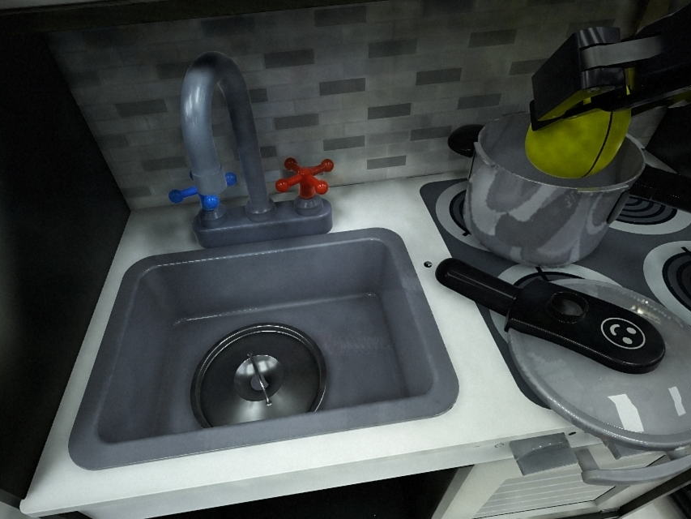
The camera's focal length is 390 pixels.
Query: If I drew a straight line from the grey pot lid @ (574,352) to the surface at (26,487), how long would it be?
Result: 13.7 inches
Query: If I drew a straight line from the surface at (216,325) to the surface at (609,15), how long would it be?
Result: 18.2 inches
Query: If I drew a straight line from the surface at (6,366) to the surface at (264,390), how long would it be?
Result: 6.8 inches
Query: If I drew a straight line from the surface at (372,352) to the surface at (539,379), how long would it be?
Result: 5.8 inches
